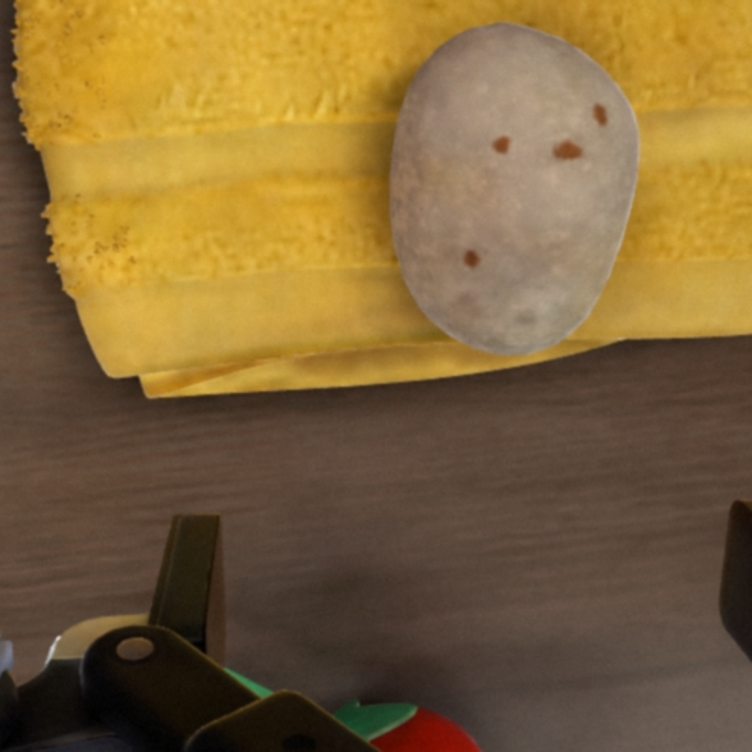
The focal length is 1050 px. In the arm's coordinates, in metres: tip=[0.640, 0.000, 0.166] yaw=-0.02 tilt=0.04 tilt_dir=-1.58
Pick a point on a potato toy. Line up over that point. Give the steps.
Potato toy: pixel (538, 227)
Spot straight below the gripper: (409, 392)
Error right in the image ≈ 0.012 m
Error up in the image ≈ 0.048 m
Image right, in the arm's axes = (cos(yaw), sin(yaw)) = (cos(-0.02), sin(-0.02)) = (1.000, -0.020)
Image up, in the arm's axes = (-sin(yaw), cos(yaw)) = (0.020, 1.000)
Move = error right × image right + error up × image up = 0.012 × (1.000, -0.020) + 0.048 × (0.020, 1.000) = (0.013, 0.048) m
Target = tip + move = (0.640, 0.000) + (0.013, 0.048) = (0.653, 0.048) m
Length of the move = √(0.013² + 0.048²) = 0.050 m
Lined up before the move (within 0.02 m)? 0.050 ≥ 0.02, so no
